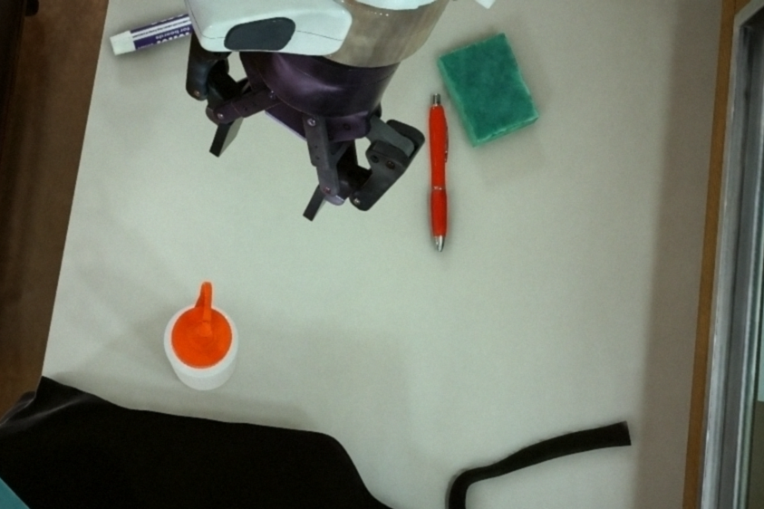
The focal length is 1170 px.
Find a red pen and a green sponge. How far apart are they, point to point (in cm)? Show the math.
Red pen: at (437, 226), depth ≈ 97.9 cm
Green sponge: at (498, 109), depth ≈ 99.3 cm
Offset across the image ≈ 11.4 cm
Depth offset = 99.3 - 97.9 = 1.4 cm
Straight-line distance = √(offset across the image² + depth offset²) = √(11.4² + 1.4²) = 11.5 cm
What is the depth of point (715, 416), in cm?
87.2
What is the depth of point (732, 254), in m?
0.895
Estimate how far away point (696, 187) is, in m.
1.013
